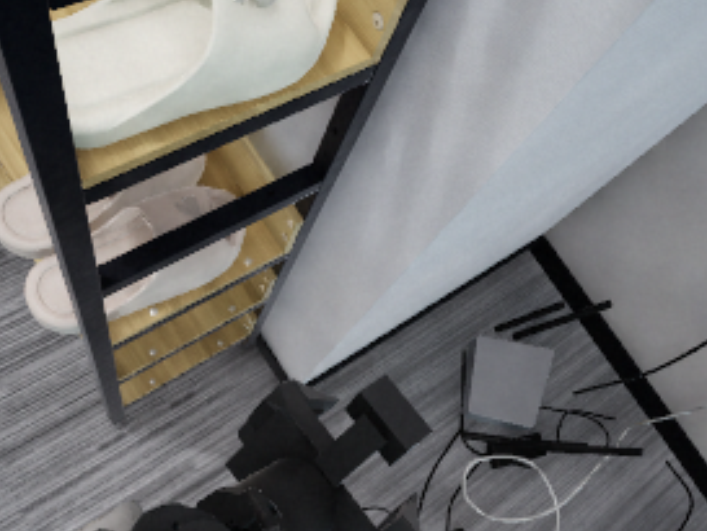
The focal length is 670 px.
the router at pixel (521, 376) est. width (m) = 0.17
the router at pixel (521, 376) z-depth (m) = 1.40
